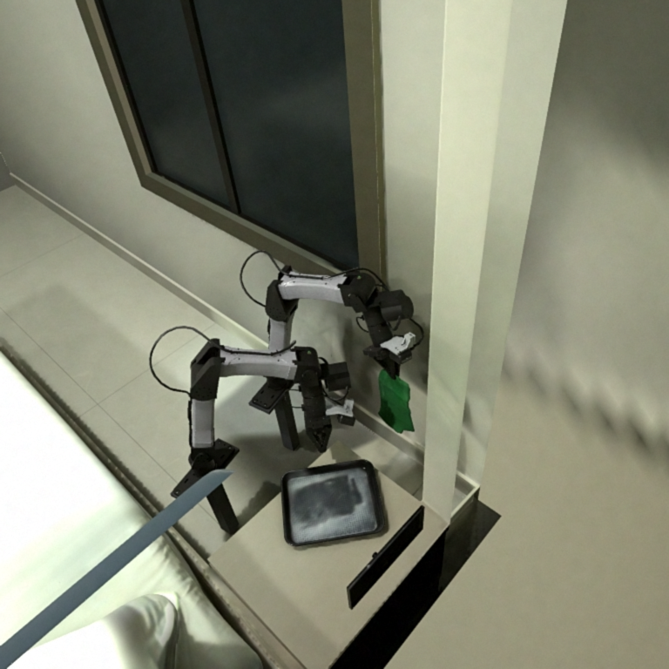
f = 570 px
the depth at the black wall switch plate at (353, 589)?
Answer:
111 centimeters
which is nearer, the spot at pixel (120, 232) or the tray at (304, 498)
Answer:
the tray at (304, 498)
How far does the green cloth at (393, 409) lie from the point of view of this shot?
Answer:
158 centimeters
Is the spot at pixel (253, 326) more remote from the camera than the spot at pixel (159, 479)? Yes or no?
Answer:
yes
I need to know which of the spot at pixel (185, 471) and the spot at pixel (85, 383) is farther from the camera.
Answer:
the spot at pixel (85, 383)
What's the range from the camera to the spot at pixel (30, 390)?
Answer:
160 centimeters
At what distance from the camera does the spot at pixel (413, 276) appear?
Answer:
145 centimeters
Could you tell me how far apart the tray at (304, 498) and the black wall switch plate at (353, 589) really are?
Answer:
39 centimeters
